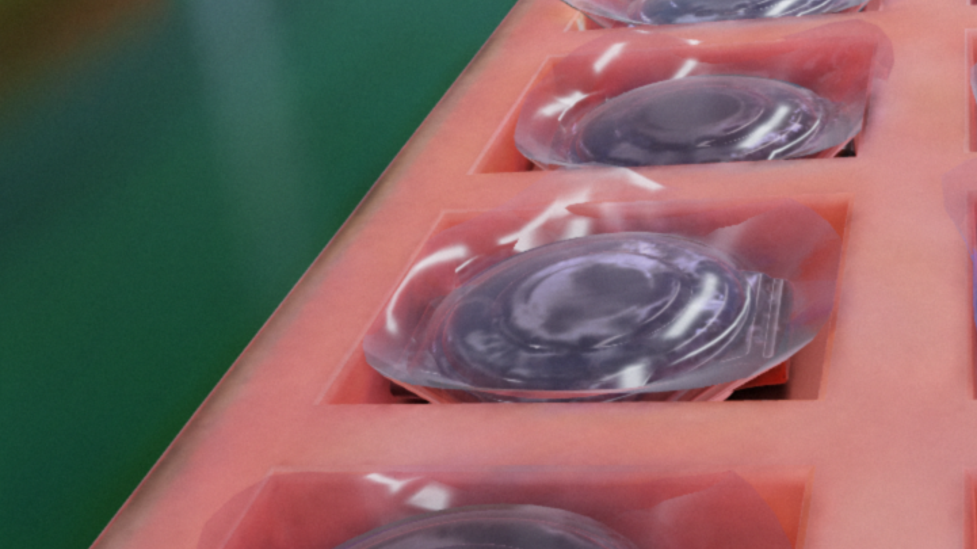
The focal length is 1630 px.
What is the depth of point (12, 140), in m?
0.41
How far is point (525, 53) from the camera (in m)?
0.33
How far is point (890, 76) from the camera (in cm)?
29.1
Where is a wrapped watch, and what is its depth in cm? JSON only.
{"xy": [648, 323], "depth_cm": 22.0}
